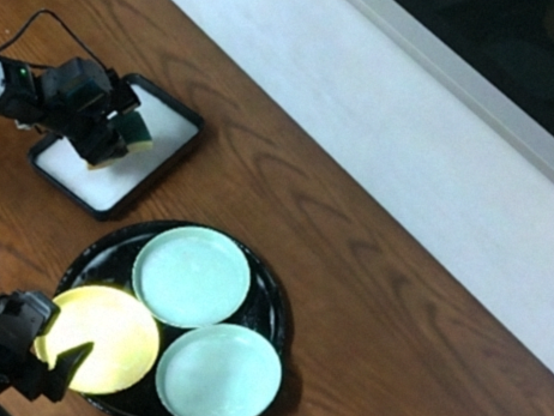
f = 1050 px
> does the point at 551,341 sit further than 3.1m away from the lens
nope
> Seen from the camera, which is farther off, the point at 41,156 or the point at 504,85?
Farther: the point at 41,156
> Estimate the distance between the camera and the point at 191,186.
I'd say 1.80m.
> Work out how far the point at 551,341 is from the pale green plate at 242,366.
0.47m or so.
